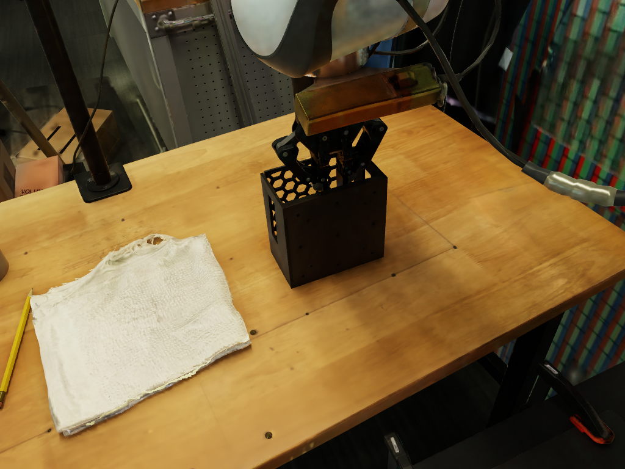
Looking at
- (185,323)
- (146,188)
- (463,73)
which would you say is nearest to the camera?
(463,73)

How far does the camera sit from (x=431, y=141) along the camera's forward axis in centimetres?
93.1

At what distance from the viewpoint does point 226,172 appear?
891mm

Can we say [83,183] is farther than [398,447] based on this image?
Yes

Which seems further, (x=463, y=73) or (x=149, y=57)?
(x=149, y=57)

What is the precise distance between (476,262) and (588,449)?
25.0cm

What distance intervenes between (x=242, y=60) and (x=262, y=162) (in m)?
0.75

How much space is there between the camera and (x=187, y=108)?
1557mm

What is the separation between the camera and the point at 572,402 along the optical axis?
63.9 cm

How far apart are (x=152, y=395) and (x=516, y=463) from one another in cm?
41.3

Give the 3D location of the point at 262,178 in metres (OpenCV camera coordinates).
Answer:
(-0.060, -0.068, 0.648)

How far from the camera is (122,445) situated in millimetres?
541

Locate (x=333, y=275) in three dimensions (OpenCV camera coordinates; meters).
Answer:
(0.028, 0.054, 0.704)

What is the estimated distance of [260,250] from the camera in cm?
74.6

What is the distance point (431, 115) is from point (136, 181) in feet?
1.78

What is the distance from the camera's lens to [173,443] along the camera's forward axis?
1.774 ft

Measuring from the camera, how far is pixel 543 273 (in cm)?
68.9

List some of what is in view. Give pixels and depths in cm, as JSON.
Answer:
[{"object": "yellow pencil", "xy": [21, 325], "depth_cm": 65.5}, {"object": "white towel", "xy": [125, 354], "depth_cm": 61.0}, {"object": "black honeycomb box", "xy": [323, 225], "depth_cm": 64.1}]
